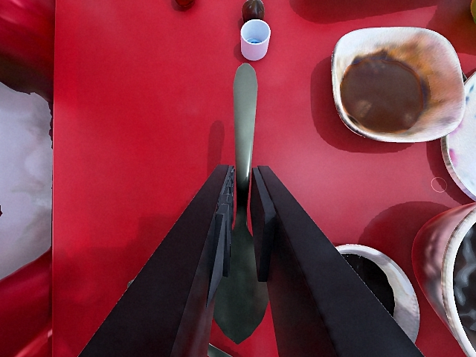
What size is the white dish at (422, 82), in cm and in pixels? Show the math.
Real size ≈ 11.3 cm
Edge pixels: (332, 84), (463, 84)
Size in pixels = 463 - 332 = 131 px
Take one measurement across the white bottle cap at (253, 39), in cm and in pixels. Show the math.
Real size ≈ 2.8 cm
Edge pixels: (240, 39), (269, 39)
Size in pixels = 269 - 240 = 29 px
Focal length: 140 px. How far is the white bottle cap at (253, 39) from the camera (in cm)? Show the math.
Depth = focal length × real size / size in pixels = 140 × 2.8 / 29 = 13.5 cm
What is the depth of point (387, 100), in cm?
13.6
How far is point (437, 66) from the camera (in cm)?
13.0
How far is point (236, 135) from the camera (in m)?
0.082
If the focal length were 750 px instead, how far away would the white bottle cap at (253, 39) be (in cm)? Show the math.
Depth = focal length × real size / size in pixels = 750 × 2.8 / 29 = 72.4 cm
